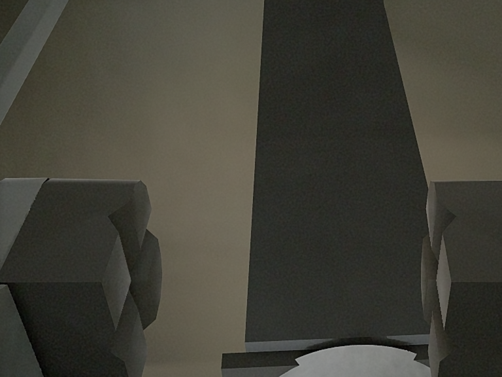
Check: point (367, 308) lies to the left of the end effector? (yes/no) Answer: no
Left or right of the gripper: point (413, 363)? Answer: right
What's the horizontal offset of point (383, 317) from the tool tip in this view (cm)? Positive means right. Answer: +3.7
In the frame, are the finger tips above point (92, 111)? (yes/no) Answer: no
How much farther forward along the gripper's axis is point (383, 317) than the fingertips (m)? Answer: 0.262
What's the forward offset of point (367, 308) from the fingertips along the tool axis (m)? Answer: 0.269
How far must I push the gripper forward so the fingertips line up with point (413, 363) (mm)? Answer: 232
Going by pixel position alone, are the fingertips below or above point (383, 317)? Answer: above
